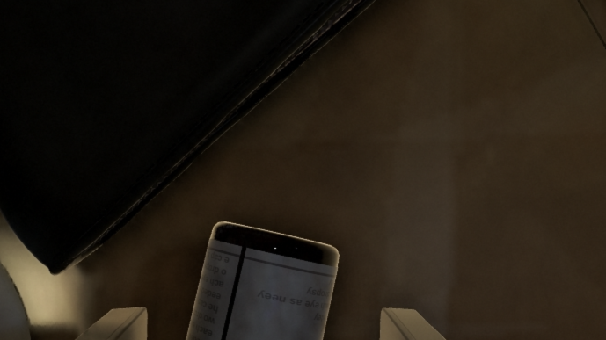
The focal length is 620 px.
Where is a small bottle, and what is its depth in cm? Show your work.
Position in the image: (269, 330)
Endpoints: (194, 302), (324, 330)
Size in the image = sqrt((324 - 194)**2 + (330 - 302)**2) = 133 px
Actual size ~ 2.5 cm
Depth = focal length * actual size / size in the image = 620 * 2.5 / 133 = 11.7 cm
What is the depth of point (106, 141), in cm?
12.0
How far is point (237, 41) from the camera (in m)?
0.115
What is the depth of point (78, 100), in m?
0.122
